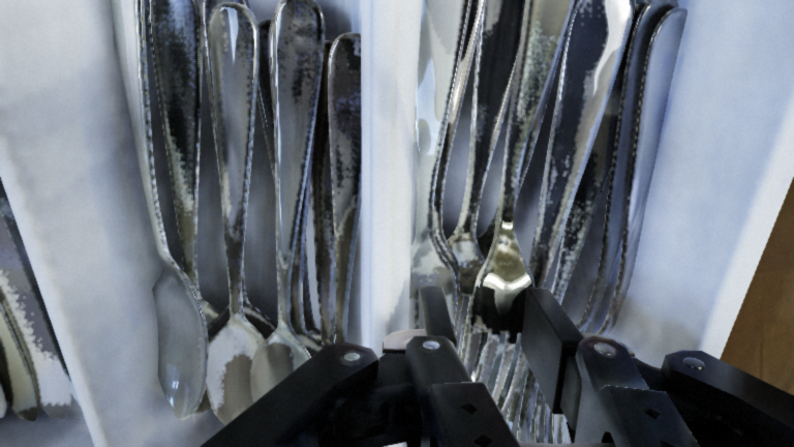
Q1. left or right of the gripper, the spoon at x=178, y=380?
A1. left

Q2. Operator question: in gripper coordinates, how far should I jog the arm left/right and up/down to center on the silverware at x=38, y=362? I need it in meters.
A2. left by 0.179 meters / down by 0.042 meters

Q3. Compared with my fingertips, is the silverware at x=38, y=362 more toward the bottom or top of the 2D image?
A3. bottom

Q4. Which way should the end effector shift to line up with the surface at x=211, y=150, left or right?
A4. left

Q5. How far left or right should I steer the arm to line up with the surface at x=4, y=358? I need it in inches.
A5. left by 7.5 inches

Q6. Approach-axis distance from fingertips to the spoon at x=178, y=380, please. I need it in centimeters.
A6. 1.6 centimeters

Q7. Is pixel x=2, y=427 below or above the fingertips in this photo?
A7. below

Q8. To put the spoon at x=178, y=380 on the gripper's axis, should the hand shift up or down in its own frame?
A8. down

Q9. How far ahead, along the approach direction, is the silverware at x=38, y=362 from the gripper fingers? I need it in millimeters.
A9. 39 millimeters

